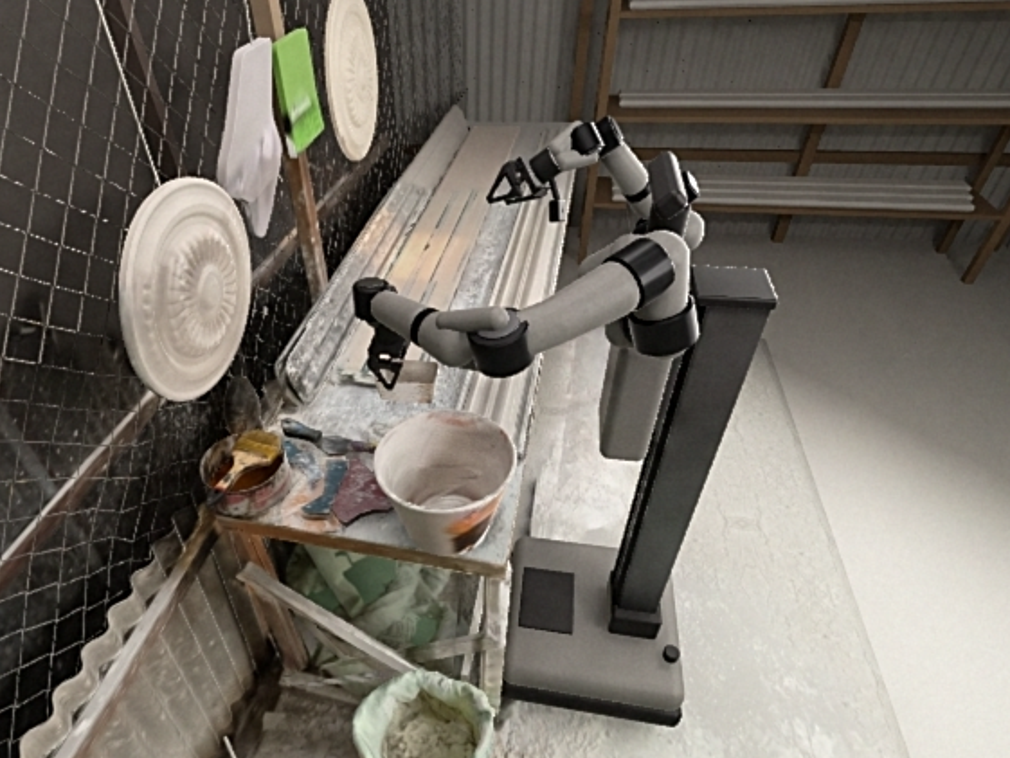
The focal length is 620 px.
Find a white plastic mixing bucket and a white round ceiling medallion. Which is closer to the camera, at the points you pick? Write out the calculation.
White plastic mixing bucket: at (468, 461), depth ≈ 124.4 cm
White round ceiling medallion: at (202, 305), depth ≈ 112.9 cm
Compare the depths: 112.9 < 124.4
Answer: white round ceiling medallion
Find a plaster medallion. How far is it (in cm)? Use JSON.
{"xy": [348, 4], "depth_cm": 162.7}
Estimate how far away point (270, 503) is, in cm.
129.0
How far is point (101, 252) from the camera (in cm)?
127.9
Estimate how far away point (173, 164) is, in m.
1.391
